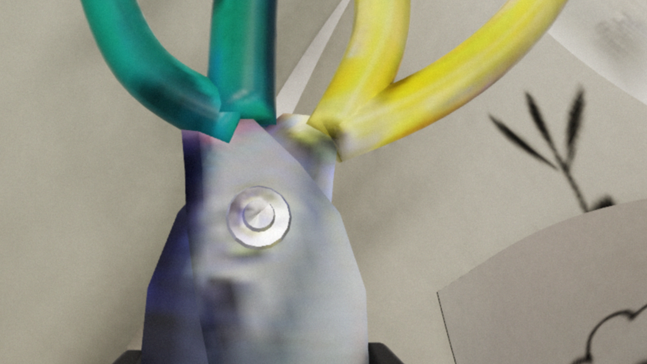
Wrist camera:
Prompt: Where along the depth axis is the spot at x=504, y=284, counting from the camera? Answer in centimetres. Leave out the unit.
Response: 22.9

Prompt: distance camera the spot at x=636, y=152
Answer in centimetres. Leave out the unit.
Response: 25.6

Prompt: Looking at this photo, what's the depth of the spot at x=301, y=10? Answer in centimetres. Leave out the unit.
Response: 23.0

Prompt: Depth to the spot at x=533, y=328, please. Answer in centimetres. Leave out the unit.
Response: 22.5

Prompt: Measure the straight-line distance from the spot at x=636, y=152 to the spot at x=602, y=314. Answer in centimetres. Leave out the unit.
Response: 6.9

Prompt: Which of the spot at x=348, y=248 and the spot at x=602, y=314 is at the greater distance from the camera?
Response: spot at x=602, y=314

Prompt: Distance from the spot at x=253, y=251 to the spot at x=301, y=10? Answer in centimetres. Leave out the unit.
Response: 14.2

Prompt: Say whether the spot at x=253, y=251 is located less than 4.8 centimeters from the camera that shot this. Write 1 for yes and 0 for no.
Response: 0

